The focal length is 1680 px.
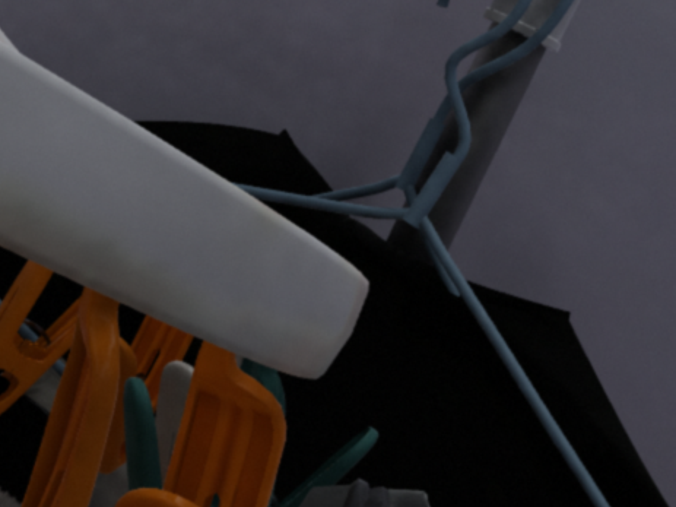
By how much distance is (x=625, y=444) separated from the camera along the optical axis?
48.5cm

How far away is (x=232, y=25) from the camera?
691mm

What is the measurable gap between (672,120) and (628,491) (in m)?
0.270

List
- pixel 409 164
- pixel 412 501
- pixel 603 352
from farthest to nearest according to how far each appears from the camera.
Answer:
pixel 603 352 > pixel 409 164 > pixel 412 501

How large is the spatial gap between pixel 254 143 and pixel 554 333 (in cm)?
13.0

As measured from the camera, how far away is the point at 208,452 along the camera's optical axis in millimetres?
246

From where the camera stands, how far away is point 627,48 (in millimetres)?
704

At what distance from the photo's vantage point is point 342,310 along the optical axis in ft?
0.721

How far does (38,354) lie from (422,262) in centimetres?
12.2

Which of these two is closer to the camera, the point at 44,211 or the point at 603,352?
the point at 44,211

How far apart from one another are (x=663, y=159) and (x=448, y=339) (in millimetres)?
233

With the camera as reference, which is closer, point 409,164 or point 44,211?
point 44,211

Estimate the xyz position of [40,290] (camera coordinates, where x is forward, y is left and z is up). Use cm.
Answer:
(49.7, 8.7, -1.1)

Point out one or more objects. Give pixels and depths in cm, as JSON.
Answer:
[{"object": "light blue clothes hanger", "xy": [405, 177], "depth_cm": 54.0}]

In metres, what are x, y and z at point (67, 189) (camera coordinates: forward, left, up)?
(0.159, 0.025, 0.006)

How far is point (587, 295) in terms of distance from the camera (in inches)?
28.46

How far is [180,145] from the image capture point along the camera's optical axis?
1.889 feet

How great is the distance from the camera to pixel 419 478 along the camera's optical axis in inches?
19.93
